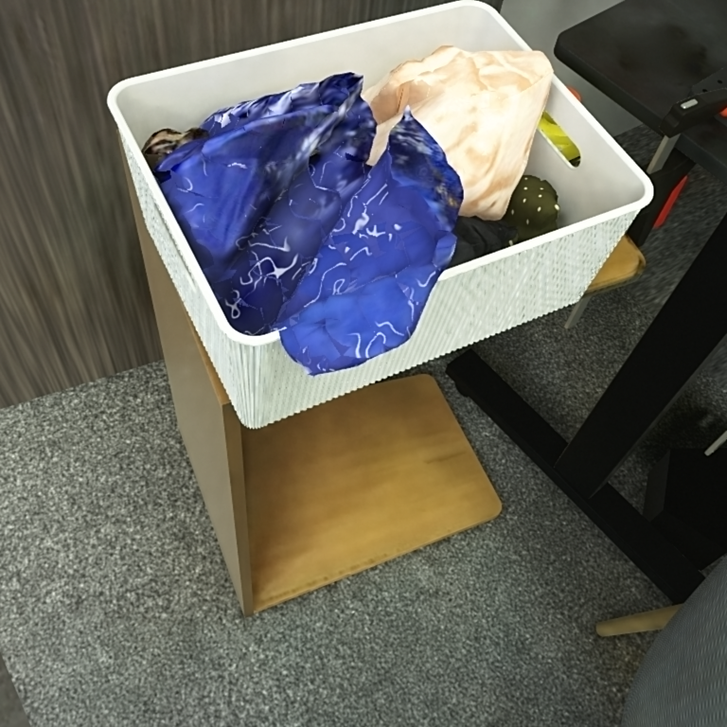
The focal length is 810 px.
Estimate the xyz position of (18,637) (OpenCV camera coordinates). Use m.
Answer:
(-0.524, 0.416, 1.227)

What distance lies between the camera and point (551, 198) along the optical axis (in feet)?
2.459

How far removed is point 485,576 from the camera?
4.420ft

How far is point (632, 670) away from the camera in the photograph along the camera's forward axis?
1286mm

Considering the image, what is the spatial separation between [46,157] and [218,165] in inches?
21.23

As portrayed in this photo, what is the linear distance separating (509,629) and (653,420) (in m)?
0.427

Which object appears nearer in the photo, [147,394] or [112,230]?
[112,230]

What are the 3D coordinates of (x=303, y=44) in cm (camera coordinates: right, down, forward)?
(-5.4, -28.8, 72.7)

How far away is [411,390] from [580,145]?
0.825 meters

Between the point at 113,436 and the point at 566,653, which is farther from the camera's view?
the point at 113,436

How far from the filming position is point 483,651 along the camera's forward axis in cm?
128.0

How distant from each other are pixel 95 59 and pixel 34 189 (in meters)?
0.211

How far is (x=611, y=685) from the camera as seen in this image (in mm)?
1271

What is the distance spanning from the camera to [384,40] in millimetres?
767

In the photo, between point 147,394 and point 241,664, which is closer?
point 241,664

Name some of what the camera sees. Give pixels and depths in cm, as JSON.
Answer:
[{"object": "blue patterned cloth", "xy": [307, 204], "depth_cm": 61.9}]

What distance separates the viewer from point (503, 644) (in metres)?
1.290

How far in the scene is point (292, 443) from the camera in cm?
142.2
